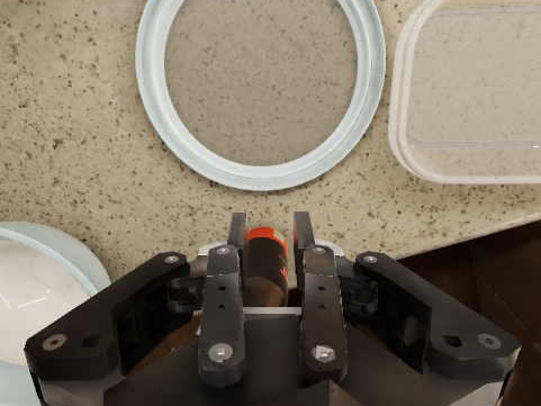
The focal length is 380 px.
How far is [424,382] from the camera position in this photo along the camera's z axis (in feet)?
0.316

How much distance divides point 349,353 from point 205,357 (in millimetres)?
40

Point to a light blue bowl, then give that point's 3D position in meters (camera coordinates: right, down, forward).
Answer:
(44, 243), at (-0.169, 0.030, 0.286)

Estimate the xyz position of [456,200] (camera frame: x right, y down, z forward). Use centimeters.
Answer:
(16.4, -0.2, 33.9)

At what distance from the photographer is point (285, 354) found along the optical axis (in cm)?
10.2

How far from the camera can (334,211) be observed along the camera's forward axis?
1.137 feet

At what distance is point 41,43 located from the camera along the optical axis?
0.301m

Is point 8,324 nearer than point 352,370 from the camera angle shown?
No

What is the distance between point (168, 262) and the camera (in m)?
0.139

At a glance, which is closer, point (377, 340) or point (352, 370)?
point (352, 370)

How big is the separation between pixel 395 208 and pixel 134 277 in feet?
0.873

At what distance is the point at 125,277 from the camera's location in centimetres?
13.1

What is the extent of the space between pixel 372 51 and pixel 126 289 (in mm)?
252

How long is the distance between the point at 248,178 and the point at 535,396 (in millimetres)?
1150

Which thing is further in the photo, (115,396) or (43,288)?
(43,288)

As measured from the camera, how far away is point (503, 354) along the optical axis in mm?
99

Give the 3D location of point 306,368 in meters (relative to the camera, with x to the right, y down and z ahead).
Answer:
(0.009, 0.040, 0.092)

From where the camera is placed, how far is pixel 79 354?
99 mm
